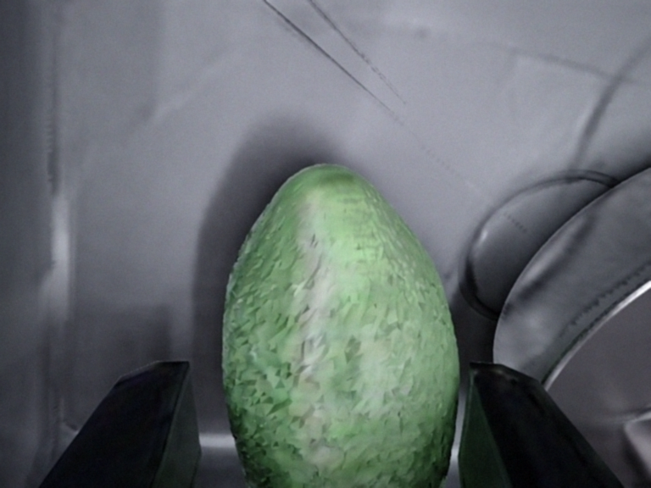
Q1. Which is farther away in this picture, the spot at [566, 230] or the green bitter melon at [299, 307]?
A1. the spot at [566, 230]

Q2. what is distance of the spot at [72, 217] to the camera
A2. 107 millimeters

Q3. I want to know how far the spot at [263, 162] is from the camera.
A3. 106 millimeters

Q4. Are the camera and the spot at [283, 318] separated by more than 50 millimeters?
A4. yep

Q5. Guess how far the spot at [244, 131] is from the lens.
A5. 102 millimeters

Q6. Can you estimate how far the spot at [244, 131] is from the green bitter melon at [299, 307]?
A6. 36 millimeters

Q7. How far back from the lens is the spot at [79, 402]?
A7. 137 millimeters

